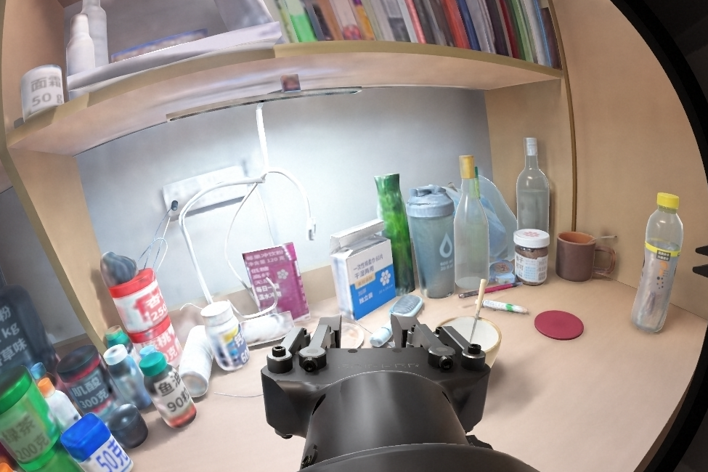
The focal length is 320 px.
Operator: How far apart are the jaw tips and the surface at <206, 46> in cm? Roughly is fine.
Robot: 28
Operator: How far apart are the jaw tips and the surface at <375, 229> in cm? Roughly is fine.
Robot: 40
Operator: How far apart are the jaw tips and the surface at <246, 262> in cm? Roughly is fine.
Robot: 40
